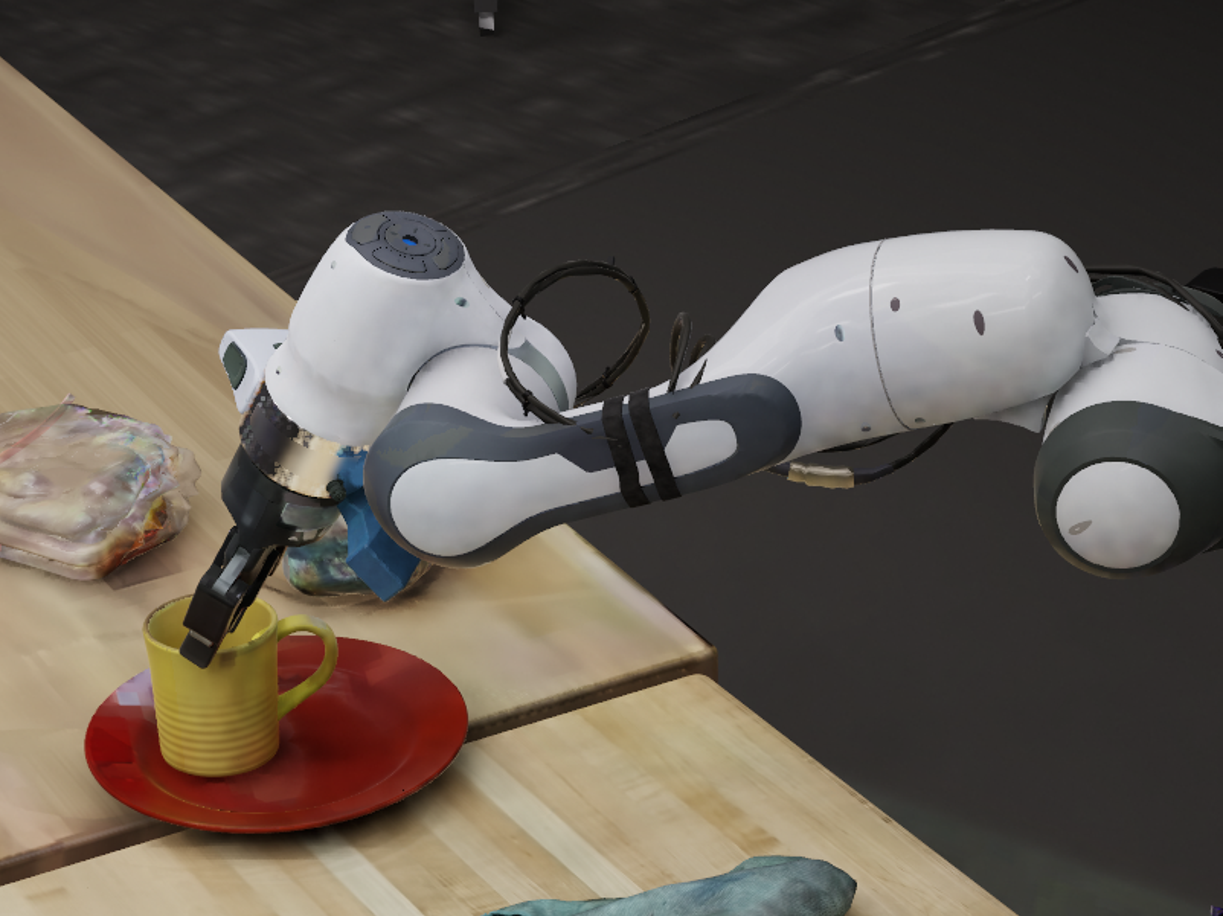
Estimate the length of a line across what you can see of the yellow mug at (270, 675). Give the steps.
True span ≈ 12.3 cm
Edges: (154, 693), (335, 666)
Span in the image = sqrt((335 - 154)^2 + (693 - 666)^2) = 183 px
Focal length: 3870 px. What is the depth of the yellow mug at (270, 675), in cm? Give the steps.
Depth = focal length * true span / span in the image = 3870 * 12.3 / 183 = 260.1 cm
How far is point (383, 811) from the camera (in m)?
2.57
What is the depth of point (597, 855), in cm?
249.7
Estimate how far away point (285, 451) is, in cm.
237.0
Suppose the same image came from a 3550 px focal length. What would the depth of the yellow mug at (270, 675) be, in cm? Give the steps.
Depth = focal length * true span / span in the image = 3550 * 12.3 / 183 = 238.6 cm
